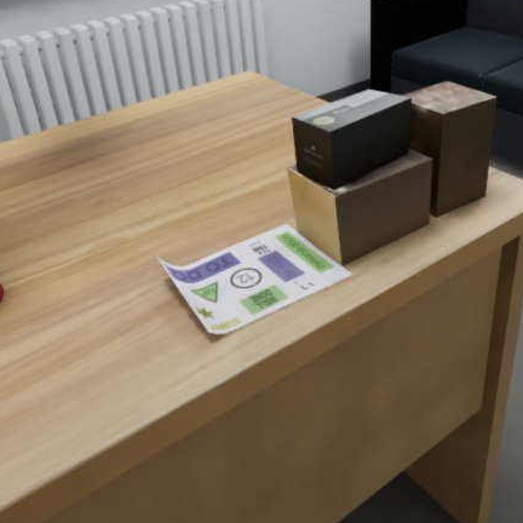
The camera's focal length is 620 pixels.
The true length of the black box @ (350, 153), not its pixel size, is 146 mm.
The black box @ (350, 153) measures 96 mm across.
